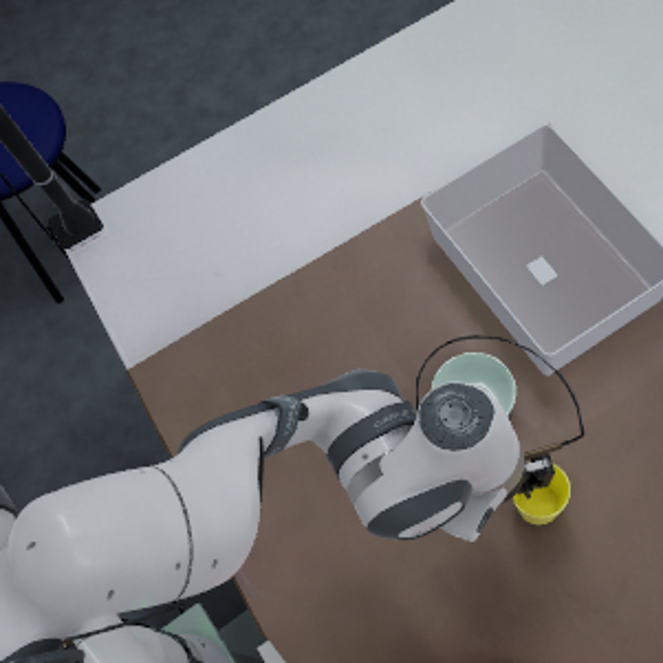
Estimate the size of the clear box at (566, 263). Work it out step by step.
True span ≈ 33.0 cm
Endpoints: (484, 161), (618, 327)
Span in the image = √((618 - 484)² + (327 - 161)²) = 213 px
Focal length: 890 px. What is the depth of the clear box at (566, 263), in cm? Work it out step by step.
Depth = focal length × true span / span in the image = 890 × 33.0 / 213 = 137.9 cm
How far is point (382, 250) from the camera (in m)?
1.416
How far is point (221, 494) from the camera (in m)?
0.716
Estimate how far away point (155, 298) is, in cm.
141.0
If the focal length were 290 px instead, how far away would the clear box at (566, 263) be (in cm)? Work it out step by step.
Depth = focal length × true span / span in the image = 290 × 33.0 / 213 = 44.9 cm
